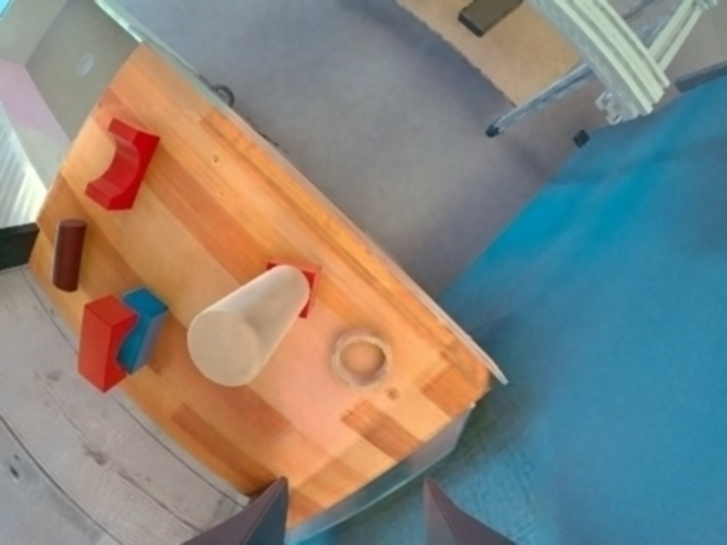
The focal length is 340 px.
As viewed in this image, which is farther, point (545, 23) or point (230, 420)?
point (545, 23)

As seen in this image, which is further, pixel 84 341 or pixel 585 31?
pixel 84 341

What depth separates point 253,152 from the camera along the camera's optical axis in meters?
0.210

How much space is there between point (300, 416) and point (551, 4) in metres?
0.327

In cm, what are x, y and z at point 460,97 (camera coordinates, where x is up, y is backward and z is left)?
(40.1, -69.1, -22.3)

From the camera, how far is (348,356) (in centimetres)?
23.4

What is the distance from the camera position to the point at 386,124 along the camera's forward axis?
709 mm

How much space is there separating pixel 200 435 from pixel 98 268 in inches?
6.61

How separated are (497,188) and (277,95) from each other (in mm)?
550

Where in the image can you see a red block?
(100, 369)

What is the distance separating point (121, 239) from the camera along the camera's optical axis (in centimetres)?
22.3

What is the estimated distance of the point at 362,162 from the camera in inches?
28.60

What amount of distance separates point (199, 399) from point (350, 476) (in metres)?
0.141

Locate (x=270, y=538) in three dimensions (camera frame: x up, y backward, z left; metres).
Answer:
(-0.092, -0.090, 0.032)

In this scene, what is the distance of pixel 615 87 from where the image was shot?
0.147m

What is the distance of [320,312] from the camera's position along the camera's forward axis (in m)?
0.228

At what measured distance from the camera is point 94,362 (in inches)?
7.03

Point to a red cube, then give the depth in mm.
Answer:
[313,277], 192 mm

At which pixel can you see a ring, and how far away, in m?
[341,344], 0.215 m

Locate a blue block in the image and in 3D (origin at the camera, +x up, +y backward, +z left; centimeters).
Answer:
[144,339], at (-4.9, -21.0, 15.9)

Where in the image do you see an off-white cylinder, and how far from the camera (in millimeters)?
(243, 334), 104 millimeters

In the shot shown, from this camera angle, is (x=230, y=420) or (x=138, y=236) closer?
(x=138, y=236)

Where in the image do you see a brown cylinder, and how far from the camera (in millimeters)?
[74,232], 201 millimeters
